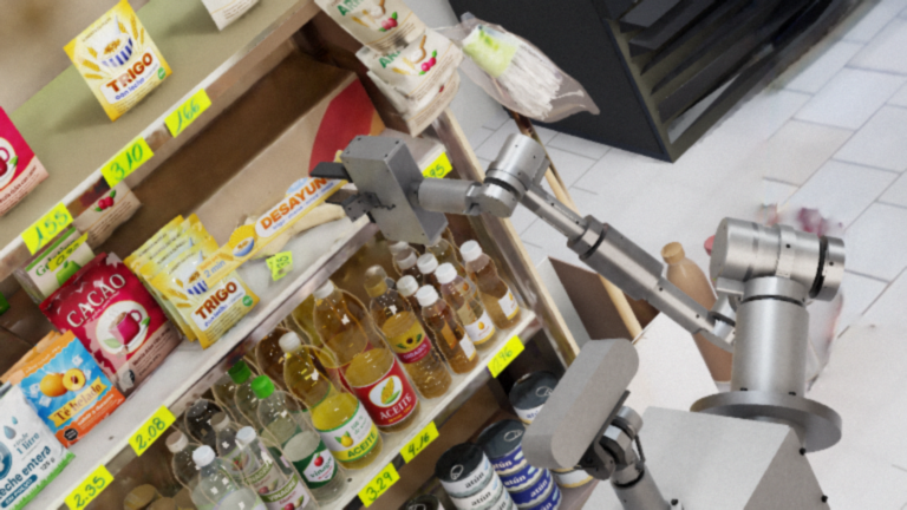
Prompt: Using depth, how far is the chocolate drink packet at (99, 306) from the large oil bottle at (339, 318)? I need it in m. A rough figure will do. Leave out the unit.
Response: 0.4

